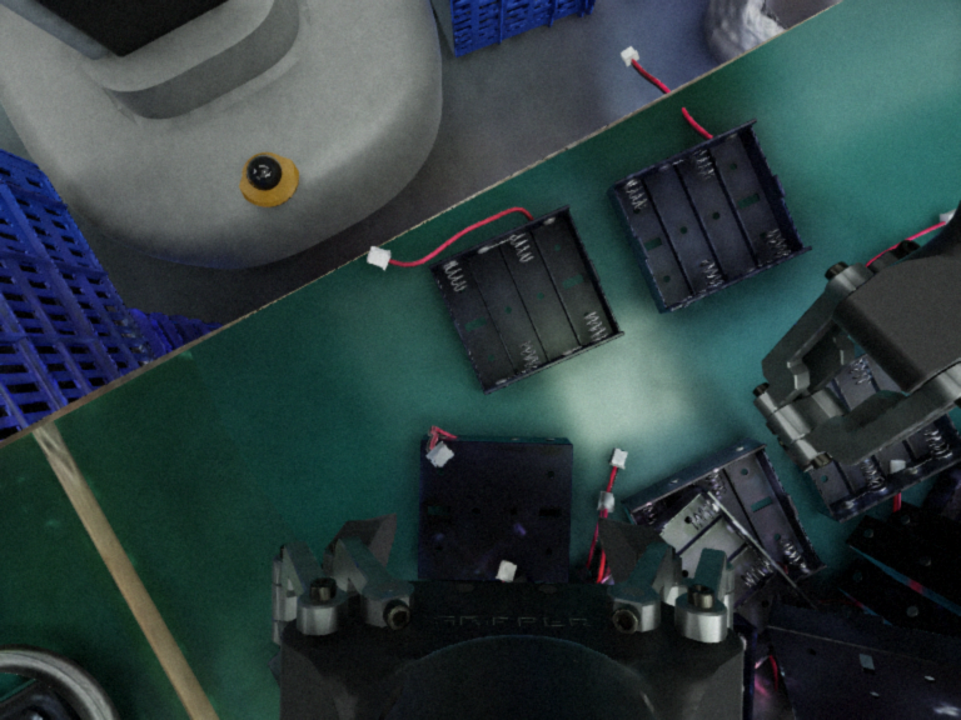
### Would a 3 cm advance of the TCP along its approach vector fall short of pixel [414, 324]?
no

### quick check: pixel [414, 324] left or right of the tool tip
left

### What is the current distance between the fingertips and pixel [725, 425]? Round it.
about 11 cm

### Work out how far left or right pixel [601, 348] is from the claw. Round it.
5 cm right

